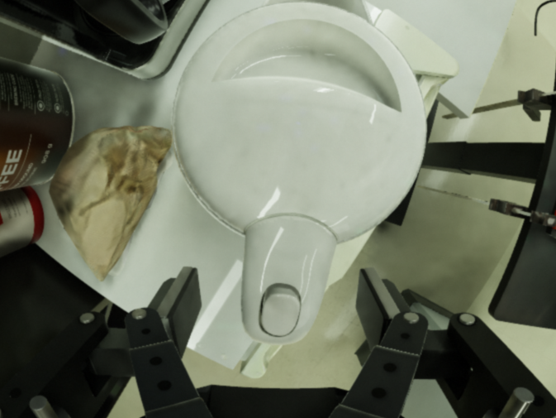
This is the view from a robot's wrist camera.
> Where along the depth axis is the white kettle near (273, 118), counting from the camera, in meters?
I'd estimate 0.098 m.
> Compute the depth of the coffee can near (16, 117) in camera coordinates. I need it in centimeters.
Depth: 20.8 cm.
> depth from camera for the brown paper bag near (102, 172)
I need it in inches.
I'd estimate 10.2 in.
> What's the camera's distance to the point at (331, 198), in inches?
Roughly 4.3 in.
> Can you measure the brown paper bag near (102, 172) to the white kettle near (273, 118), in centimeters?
Roughly 23.3 cm.
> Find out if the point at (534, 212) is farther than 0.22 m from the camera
yes
